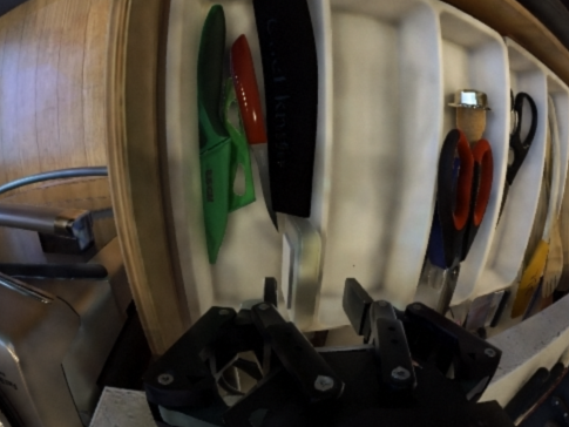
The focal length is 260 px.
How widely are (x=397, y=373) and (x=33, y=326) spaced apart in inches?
5.67

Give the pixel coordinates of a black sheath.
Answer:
(288, 129)

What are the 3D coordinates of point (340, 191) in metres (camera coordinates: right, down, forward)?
(0.047, -0.018, 0.217)

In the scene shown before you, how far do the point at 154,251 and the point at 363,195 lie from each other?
170 millimetres

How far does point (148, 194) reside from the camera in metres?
0.13

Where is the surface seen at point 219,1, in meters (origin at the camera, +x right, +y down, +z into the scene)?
(-0.047, -0.167, 0.155)

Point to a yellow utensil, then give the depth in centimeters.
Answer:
(527, 290), 23.1 centimeters

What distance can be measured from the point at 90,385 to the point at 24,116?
1.30m

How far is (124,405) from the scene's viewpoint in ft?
0.32

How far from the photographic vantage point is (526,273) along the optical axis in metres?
0.23

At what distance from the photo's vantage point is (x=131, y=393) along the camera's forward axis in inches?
4.14

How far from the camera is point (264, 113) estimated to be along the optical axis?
0.19 m

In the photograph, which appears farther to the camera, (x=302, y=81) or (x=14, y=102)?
(x=14, y=102)

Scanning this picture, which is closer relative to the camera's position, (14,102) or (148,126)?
(148,126)

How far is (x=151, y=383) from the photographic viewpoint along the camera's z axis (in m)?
0.06

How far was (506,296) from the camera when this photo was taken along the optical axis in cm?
29.8

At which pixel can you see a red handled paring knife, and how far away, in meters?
[243, 82], 0.171 meters

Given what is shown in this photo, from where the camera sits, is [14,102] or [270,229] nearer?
[270,229]

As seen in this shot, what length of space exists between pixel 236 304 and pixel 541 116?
40.1cm

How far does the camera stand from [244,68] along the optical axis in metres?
0.17

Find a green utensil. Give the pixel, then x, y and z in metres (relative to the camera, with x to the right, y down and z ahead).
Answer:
(215, 163), at (-0.050, -0.037, 0.185)
